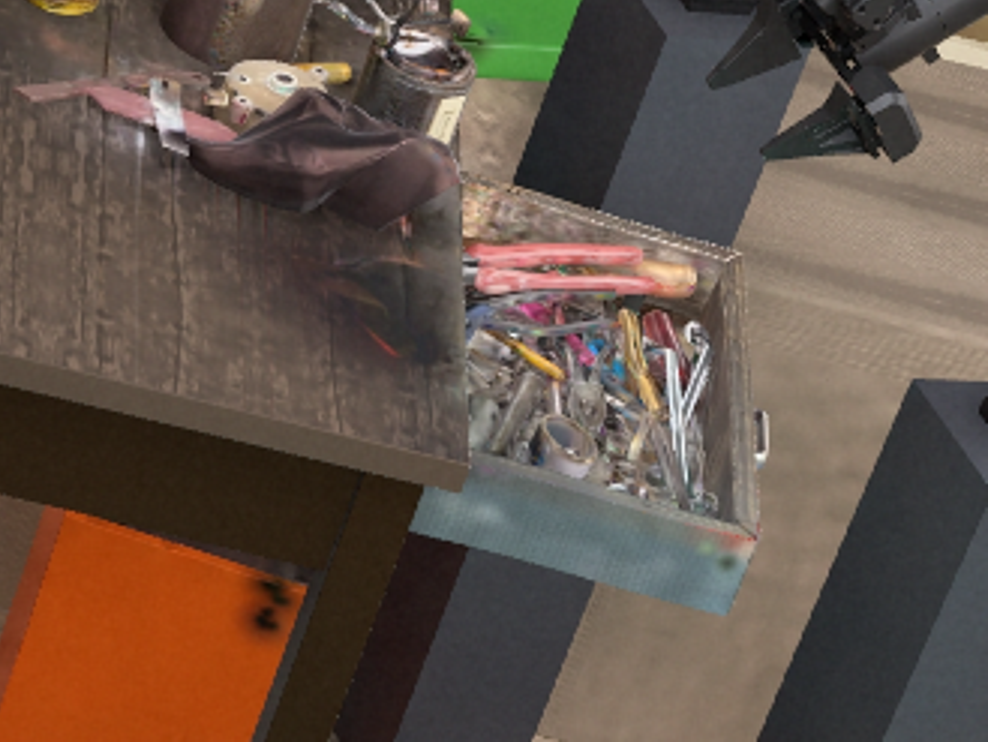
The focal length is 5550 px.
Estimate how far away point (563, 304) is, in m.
4.306
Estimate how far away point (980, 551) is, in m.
4.127
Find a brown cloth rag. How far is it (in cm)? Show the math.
Position in the image: (367, 181)
Endpoints: (304, 212), (342, 99)
Apparent size = sqrt((342 - 304)^2 + (212 - 99)^2) = 119 px
Physical size ≈ 8.9 cm
Depth = focal length * physical size / apparent size = 5550 * 8.9 / 119 = 415.1 cm
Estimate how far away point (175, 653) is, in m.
4.642
